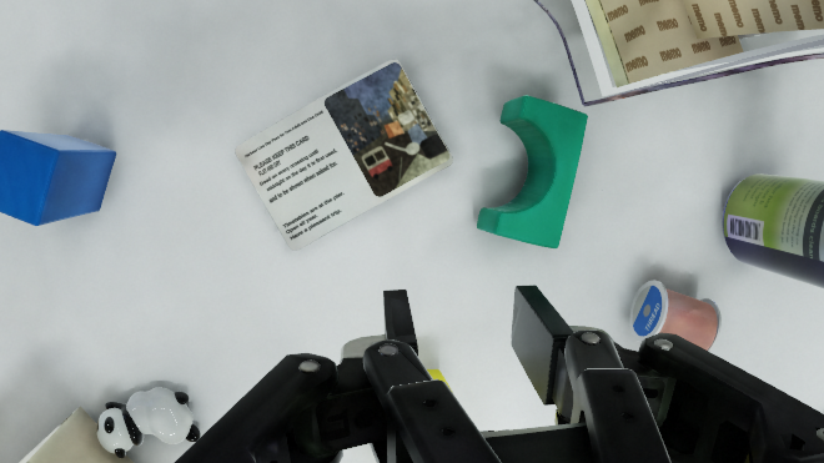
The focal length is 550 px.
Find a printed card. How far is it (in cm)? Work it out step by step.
Position in the image: (306, 176)
Edges: (261, 200), (425, 109)
Apparent span = sqrt((425 - 261)^2 + (200 - 109)^2) = 188 px
Real span: about 8.3 cm
Distance = focal length * real span / apparent span = 550 * 8.3 / 188 = 24.3 cm
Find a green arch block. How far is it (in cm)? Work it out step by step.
Position in the image: (546, 186)
Edges: (517, 240), (548, 101)
Apparent span = sqrt((548 - 517)^2 + (240 - 101)^2) = 142 px
Real span: about 6.0 cm
Distance = focal length * real span / apparent span = 550 * 6.0 / 142 = 23.2 cm
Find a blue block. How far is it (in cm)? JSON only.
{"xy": [19, 191], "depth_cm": 16.9}
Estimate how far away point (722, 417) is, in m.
0.104
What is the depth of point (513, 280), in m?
0.259
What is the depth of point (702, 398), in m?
0.118
